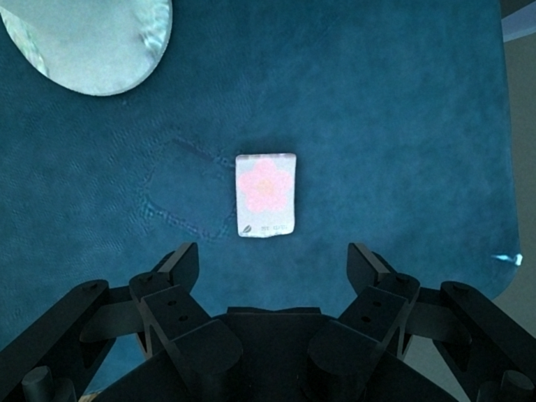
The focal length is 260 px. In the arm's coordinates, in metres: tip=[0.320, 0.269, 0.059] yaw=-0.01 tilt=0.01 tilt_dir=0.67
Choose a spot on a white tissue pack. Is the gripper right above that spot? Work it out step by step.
White tissue pack: at (262, 204)
Spot straight below the gripper: (271, 213)
Gap right in the picture: about -0.008 m
Gap up in the picture: about 0.009 m
Picture right, in the arm's axes = (cos(yaw), sin(yaw)) = (cos(-0.01), sin(-0.01)) = (1.000, -0.010)
Picture up, in the arm's axes = (-sin(yaw), cos(yaw)) = (0.010, 1.000)
Move = gap right * picture right + gap up * picture up = -0.008 * (1.000, -0.010) + 0.009 * (0.010, 1.000) = (-0.008, 0.009) m
Target = tip + move = (0.320, 0.269) + (-0.008, 0.009) = (0.312, 0.278) m
Distance to move = sqrt((-0.008)^2 + 0.009^2) = 0.012 m
Lined up (within 0.02 m)? 0.012 < 0.02, so yes
